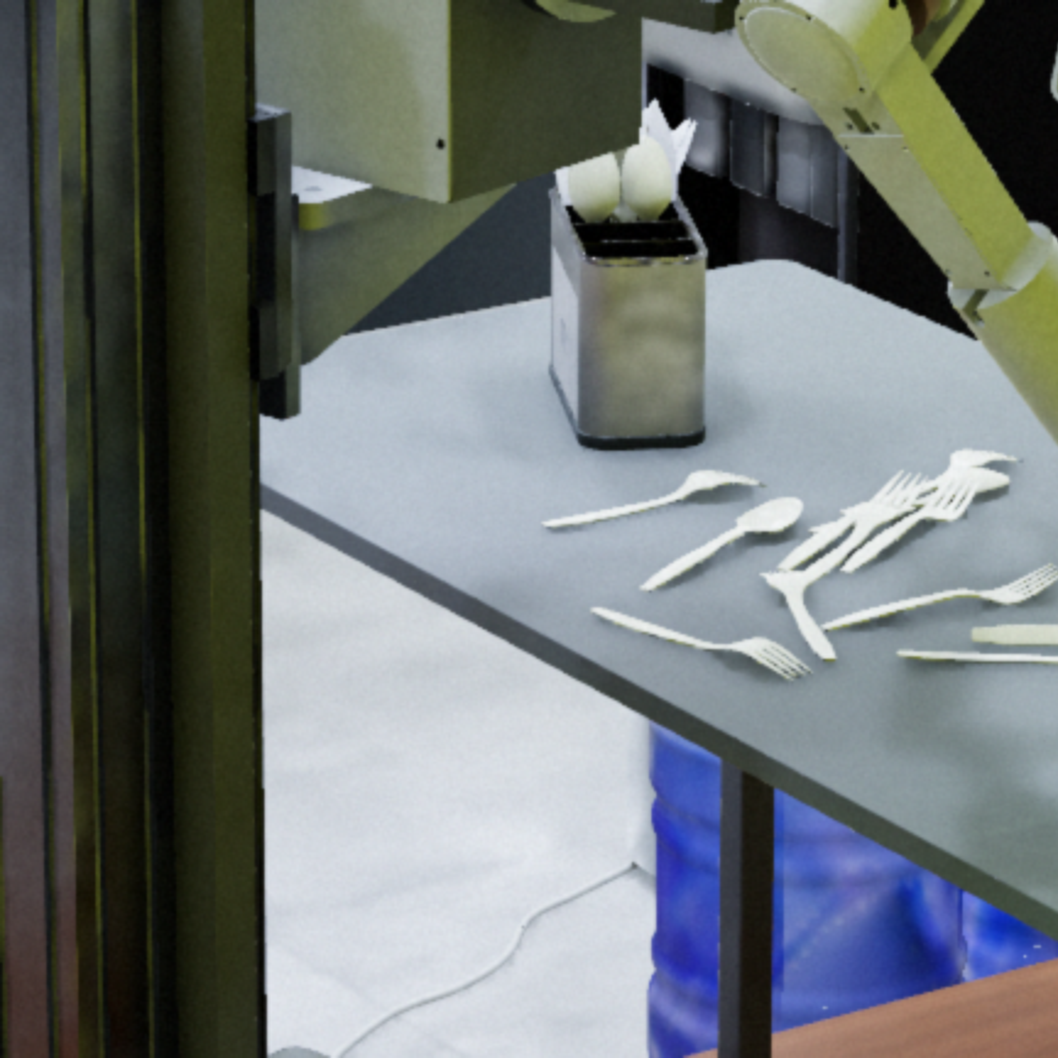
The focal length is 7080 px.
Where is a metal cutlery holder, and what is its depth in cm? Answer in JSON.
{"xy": [601, 270], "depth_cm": 460.5}
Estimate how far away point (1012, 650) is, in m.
4.30
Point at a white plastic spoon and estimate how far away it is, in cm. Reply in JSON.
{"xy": [647, 167], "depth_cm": 469.5}
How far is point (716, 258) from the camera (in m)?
6.22
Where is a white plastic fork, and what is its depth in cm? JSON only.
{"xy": [797, 584], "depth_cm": 437.5}
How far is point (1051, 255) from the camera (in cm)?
380.3
